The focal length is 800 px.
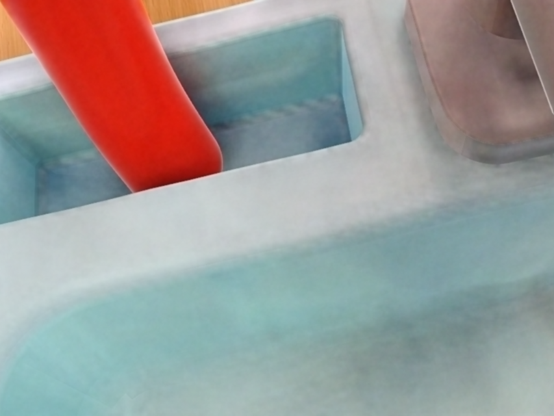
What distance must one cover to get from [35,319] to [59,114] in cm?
6.1

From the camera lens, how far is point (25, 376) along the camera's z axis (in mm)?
184

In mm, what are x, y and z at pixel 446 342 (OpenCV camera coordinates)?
(46, 37, 218)

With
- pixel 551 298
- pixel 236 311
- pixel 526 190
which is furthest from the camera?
pixel 551 298

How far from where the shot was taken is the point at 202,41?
0.200 metres

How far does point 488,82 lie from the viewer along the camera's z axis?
0.174 meters

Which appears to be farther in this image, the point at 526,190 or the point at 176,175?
the point at 176,175

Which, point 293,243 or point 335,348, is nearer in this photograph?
point 293,243

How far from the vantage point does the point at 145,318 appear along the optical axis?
19.3cm

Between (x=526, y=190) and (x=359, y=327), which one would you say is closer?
(x=526, y=190)

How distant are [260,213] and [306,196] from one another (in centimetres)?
1.1

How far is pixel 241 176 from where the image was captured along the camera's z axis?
18.5 cm

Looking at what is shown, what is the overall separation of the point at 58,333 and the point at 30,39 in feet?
0.222

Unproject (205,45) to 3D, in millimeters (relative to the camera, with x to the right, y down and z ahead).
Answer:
(-18, -41, 200)

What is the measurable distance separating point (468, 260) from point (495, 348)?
3.4cm

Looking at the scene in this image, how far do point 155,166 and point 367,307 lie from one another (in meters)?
0.066

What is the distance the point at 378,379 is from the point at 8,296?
0.099 metres

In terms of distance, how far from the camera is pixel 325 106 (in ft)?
0.758

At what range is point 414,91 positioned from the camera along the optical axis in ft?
0.615

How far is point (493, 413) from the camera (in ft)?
0.696

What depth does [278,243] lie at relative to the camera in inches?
7.05

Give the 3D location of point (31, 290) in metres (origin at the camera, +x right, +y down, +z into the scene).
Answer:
(-0.055, 0.019, 0.180)

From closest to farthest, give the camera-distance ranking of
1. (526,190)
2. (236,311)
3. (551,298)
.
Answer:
(526,190) < (236,311) < (551,298)
